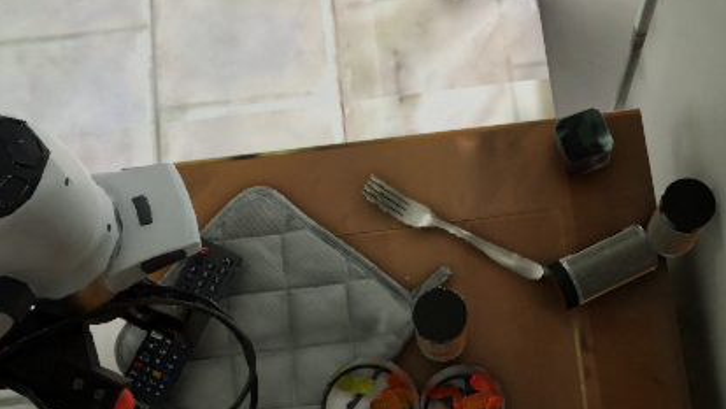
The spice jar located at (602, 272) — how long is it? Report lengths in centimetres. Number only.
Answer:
7.7
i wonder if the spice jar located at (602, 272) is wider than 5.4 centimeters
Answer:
No.
